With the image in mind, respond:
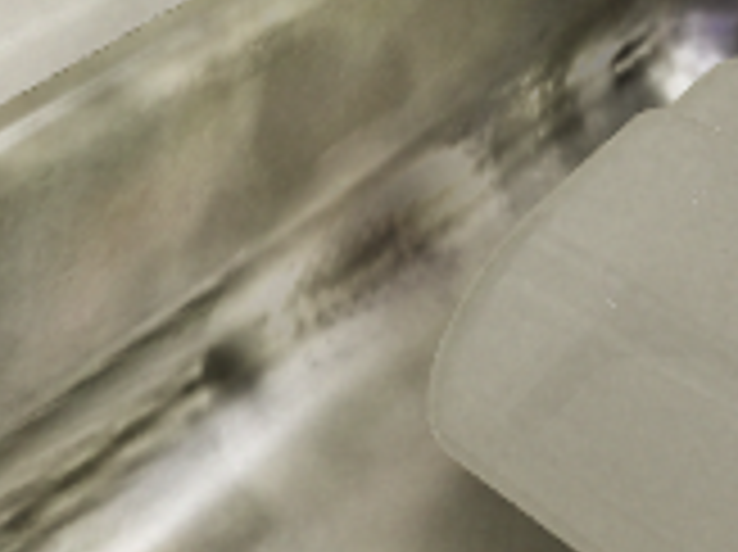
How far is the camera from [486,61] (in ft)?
1.181

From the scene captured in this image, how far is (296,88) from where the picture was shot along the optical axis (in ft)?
0.957

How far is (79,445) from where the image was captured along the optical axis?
0.986 ft

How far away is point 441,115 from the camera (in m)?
0.357

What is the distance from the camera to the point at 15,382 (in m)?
0.270
